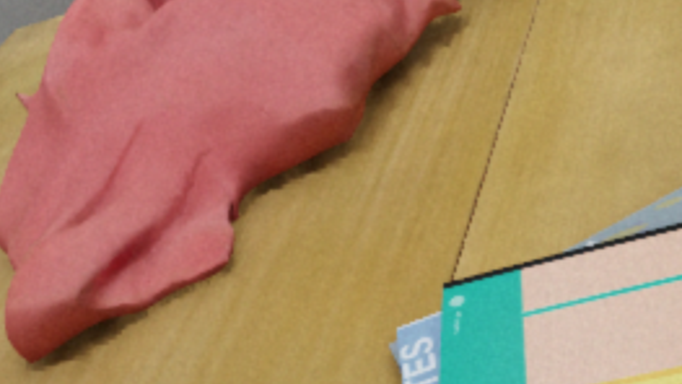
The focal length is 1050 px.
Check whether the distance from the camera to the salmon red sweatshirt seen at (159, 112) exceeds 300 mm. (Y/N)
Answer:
Y
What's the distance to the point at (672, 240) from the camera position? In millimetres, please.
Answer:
517
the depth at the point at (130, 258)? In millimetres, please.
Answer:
734
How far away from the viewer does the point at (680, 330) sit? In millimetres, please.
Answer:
473
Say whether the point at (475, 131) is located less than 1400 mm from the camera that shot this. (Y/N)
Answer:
Y
